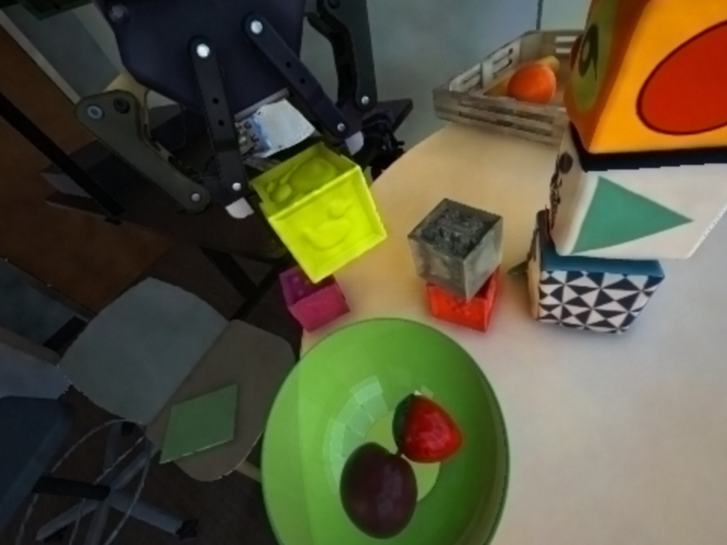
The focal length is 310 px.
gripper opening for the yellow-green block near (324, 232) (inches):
2.2
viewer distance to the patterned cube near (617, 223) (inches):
7.7
